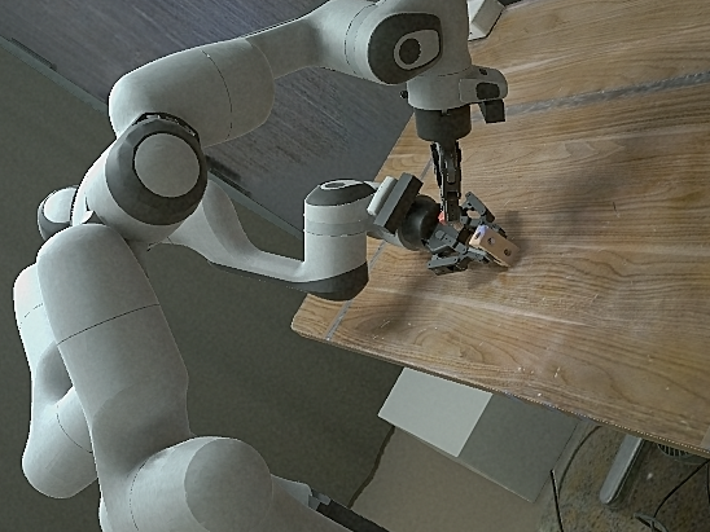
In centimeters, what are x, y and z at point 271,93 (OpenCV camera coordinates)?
(-9.5, -19.6, 134.9)

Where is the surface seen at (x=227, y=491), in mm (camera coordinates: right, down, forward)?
(-118, 210, 1107)

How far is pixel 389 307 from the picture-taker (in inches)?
76.50

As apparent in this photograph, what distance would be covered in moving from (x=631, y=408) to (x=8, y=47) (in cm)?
240.1

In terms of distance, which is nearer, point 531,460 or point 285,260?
point 285,260

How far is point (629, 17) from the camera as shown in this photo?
1790mm

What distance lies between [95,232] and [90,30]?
2230mm

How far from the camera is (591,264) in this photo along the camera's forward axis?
149.3 centimetres

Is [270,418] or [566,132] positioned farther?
[270,418]

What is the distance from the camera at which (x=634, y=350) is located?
1318 mm

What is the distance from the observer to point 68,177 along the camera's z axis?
3.24 metres

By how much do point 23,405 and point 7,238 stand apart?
0.45 m

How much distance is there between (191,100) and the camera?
128.1cm

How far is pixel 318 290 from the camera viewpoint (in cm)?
181.7

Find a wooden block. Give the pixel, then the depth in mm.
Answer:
[508,250], 1673 mm

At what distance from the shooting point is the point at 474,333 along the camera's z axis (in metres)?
1.65

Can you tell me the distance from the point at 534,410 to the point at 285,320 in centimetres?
94.3

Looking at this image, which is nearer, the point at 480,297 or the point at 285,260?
the point at 480,297
